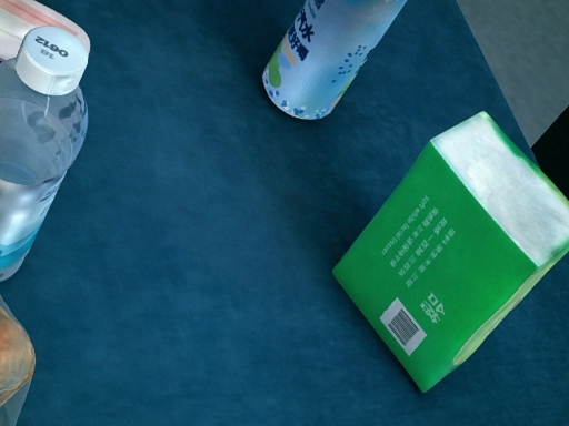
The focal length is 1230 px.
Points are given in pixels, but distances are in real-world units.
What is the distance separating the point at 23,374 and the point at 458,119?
1.503 ft

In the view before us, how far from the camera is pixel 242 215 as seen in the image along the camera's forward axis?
77.6 cm

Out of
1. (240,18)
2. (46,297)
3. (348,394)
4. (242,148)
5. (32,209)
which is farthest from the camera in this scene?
(240,18)

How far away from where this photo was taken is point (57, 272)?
689 mm

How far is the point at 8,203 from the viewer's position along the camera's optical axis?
0.599m

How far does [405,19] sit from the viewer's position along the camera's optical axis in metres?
0.979

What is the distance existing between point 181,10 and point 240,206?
0.173 metres

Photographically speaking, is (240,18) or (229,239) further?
(240,18)

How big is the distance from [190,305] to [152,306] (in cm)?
2.4

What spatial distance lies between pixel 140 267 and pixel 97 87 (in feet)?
0.458

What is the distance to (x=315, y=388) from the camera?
2.352 feet

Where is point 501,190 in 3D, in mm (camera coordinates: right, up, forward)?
(123, 13, 695)

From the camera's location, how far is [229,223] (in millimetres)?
767

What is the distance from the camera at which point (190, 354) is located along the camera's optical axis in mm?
694

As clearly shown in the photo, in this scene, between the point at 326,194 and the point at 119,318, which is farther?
the point at 326,194

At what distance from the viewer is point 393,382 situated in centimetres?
74.6

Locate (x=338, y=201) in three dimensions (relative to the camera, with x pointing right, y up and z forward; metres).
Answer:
(0.036, 0.008, 0.821)

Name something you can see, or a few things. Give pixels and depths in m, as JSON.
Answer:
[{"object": "green box", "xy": [493, 243], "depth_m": 0.675}, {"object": "light blue drink can", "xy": [310, 81], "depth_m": 0.821}]
